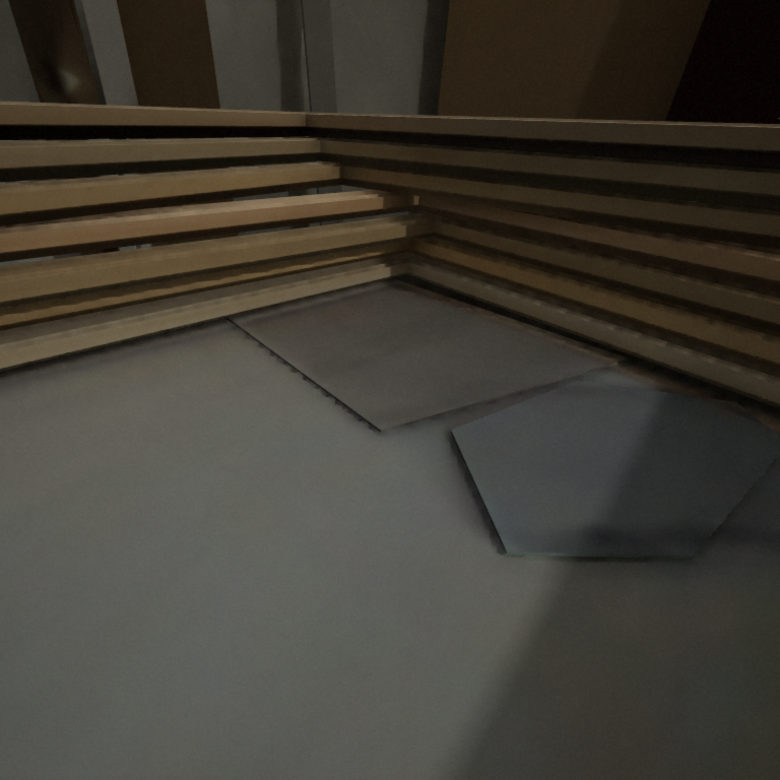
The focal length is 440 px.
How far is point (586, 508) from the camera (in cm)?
13.3
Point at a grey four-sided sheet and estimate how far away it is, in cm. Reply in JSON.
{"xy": [400, 378], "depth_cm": 19.8}
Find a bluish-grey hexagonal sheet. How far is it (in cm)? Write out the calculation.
Position in the image: (667, 462)
Endpoints: (465, 465), (763, 472)
Apparent span = √((763 − 465)² + (472 − 465)²) = 298 px
True span ≈ 10.1 cm
Distance from the camera = focal length × true span / apparent span = 440 × 10.1 / 298 = 14.9 cm
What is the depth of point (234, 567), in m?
0.116
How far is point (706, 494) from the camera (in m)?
0.140
